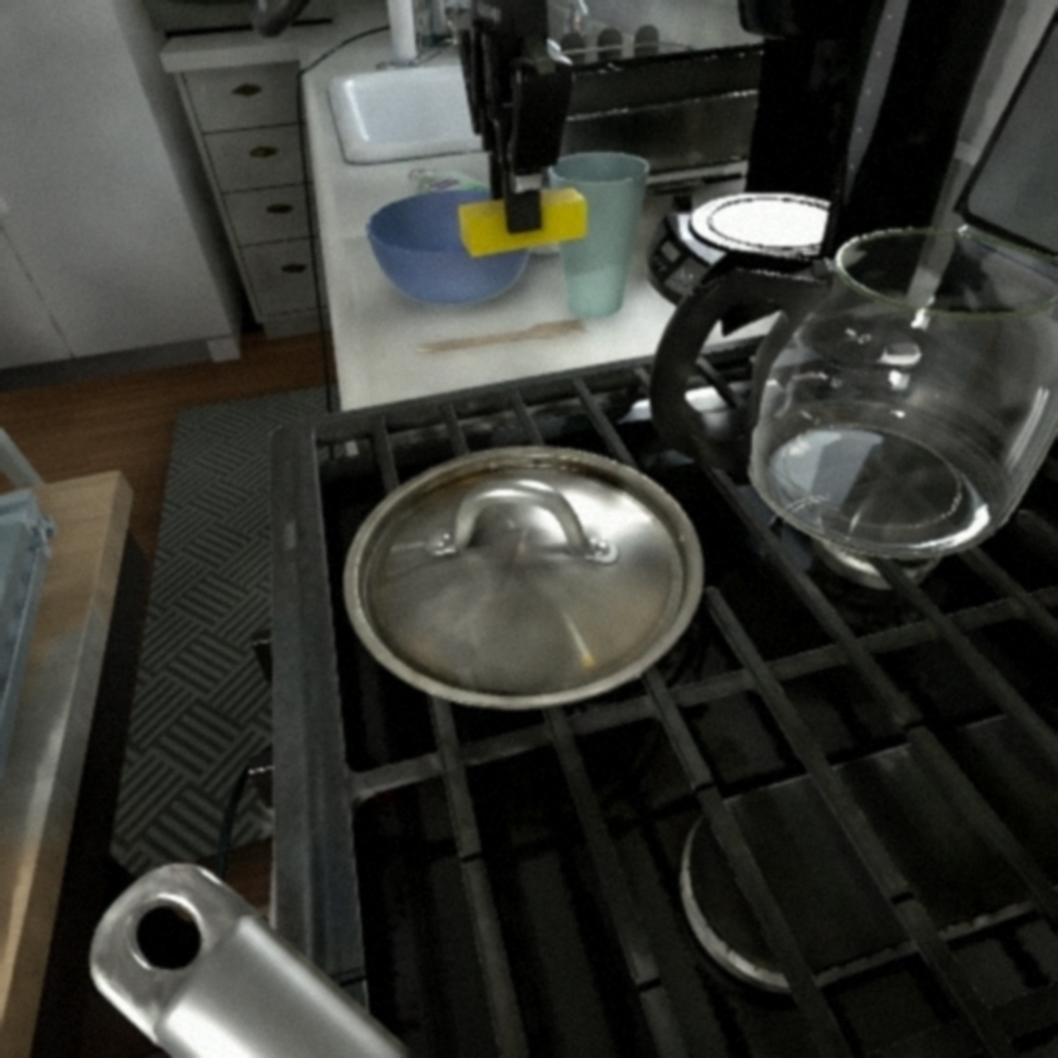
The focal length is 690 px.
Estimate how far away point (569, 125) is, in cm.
80.3
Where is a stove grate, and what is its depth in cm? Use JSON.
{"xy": [300, 858], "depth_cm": 28.2}
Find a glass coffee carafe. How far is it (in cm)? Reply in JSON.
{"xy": [926, 329], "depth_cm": 30.7}
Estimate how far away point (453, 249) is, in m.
0.787
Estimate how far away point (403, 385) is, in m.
0.600
